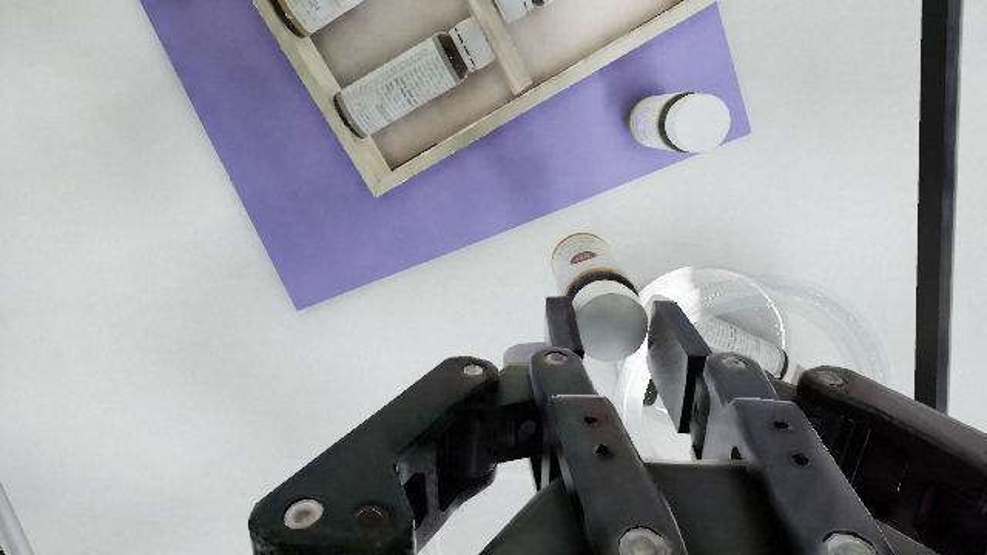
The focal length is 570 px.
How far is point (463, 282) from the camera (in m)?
0.317
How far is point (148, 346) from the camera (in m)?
0.332
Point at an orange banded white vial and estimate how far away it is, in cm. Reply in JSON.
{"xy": [586, 250], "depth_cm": 20.1}
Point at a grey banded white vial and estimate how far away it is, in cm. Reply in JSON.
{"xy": [370, 93], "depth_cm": 26.5}
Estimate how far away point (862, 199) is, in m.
0.299
